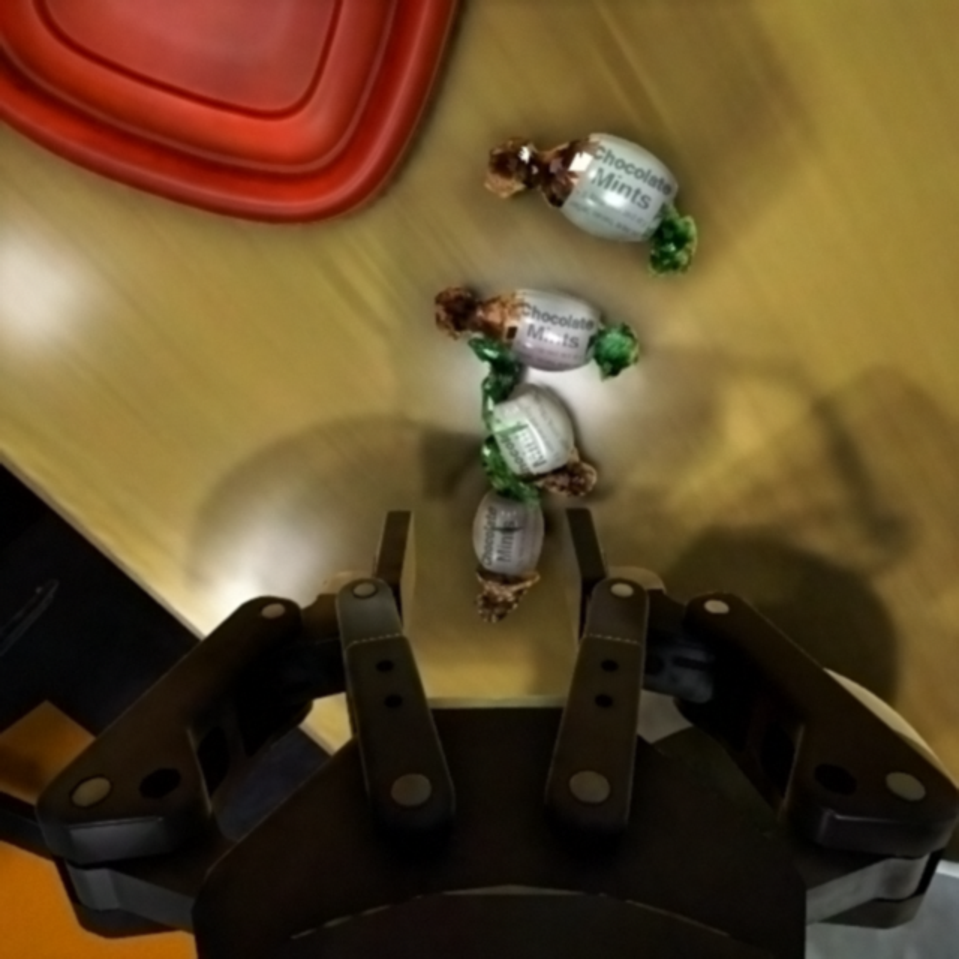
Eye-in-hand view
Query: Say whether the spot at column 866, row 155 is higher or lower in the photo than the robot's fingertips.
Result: higher
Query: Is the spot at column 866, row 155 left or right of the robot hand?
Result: right
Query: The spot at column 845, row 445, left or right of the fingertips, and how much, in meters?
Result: right 0.102 m
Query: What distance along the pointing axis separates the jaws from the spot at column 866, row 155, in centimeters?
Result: 1.7 cm
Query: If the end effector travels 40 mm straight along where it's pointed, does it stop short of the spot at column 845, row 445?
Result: nope
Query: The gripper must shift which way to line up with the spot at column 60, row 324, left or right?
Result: left
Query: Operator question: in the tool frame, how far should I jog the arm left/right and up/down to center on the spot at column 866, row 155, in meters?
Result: right 0.091 m / up 0.097 m
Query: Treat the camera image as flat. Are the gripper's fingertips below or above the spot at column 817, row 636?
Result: above
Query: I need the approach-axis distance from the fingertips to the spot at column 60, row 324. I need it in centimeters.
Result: 1.9 cm
